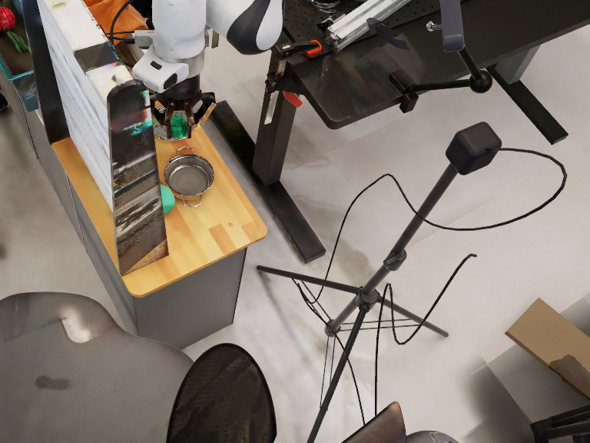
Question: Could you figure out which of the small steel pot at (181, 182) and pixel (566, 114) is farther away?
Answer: pixel (566, 114)

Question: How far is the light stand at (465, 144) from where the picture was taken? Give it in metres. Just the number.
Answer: 0.99

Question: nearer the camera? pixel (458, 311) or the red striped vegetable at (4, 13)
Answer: red striped vegetable at (4, 13)

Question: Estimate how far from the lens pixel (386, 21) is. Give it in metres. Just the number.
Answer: 1.53

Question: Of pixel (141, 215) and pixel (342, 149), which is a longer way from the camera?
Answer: pixel (342, 149)

